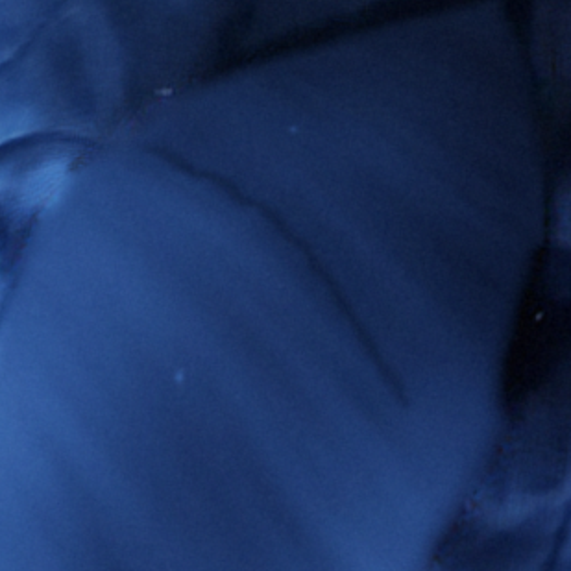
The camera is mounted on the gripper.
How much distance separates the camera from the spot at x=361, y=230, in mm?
About 267 mm
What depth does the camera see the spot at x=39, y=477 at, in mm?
About 268 mm
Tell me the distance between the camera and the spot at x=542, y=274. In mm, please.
About 257 mm
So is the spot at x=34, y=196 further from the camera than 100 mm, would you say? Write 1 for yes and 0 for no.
1
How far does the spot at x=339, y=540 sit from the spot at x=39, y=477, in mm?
About 66 mm
